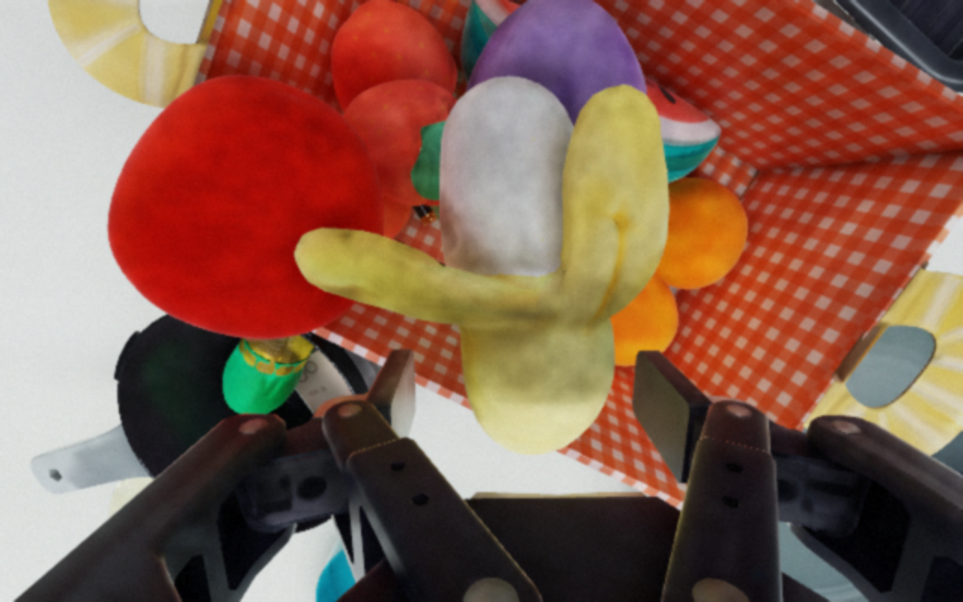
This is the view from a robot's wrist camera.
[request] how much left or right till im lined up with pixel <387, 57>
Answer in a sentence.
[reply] I need to move sideways to line up with pixel <387, 57>, and the move is 5.1 centimetres left.
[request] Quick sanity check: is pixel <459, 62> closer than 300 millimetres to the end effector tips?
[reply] Yes
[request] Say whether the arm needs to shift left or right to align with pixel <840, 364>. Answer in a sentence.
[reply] For alignment with pixel <840, 364>, the direction of travel is right.
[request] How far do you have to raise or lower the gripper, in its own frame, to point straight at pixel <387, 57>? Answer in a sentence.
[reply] The TCP, moving up or down in gripper coordinates to center on pixel <387, 57>, needs to go 10.8 centimetres up.
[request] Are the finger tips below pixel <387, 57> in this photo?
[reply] Yes.
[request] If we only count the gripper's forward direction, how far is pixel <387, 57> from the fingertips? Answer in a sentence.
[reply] The gripper's remaining advance to be level with pixel <387, 57> is 6.1 centimetres.
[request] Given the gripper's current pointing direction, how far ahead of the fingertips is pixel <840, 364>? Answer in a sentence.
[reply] In the gripper's forward direction, the gap from the tips to pixel <840, 364> measures 2.5 centimetres.
